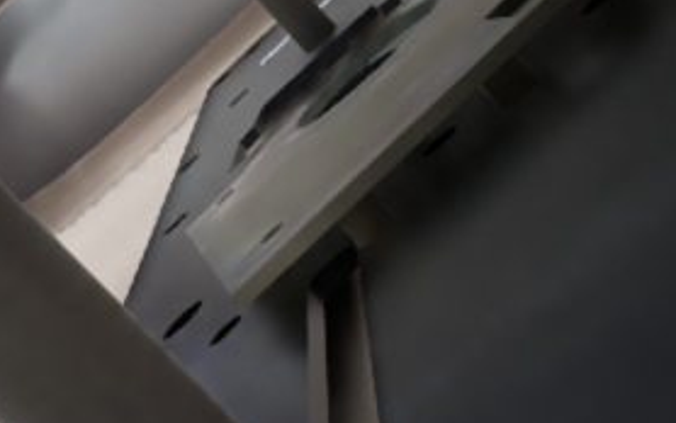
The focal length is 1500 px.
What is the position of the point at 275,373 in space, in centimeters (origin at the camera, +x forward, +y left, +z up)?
(11.3, 0.5, -1.2)

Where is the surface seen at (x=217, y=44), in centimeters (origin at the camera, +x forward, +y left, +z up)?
(43.1, 3.5, 4.8)

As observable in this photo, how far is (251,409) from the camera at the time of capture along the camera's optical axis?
0.109 meters

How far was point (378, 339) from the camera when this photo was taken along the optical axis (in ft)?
0.329

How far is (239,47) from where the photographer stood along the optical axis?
1.394 feet

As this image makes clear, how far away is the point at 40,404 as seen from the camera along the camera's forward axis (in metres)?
0.058

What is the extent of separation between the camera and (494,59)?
120mm

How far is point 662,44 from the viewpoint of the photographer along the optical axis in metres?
0.106

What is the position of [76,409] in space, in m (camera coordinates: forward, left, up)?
(0.058, 0.010, -0.008)

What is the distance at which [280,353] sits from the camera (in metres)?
0.116

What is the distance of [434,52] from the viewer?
5.46 inches

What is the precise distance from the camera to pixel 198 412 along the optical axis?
61mm
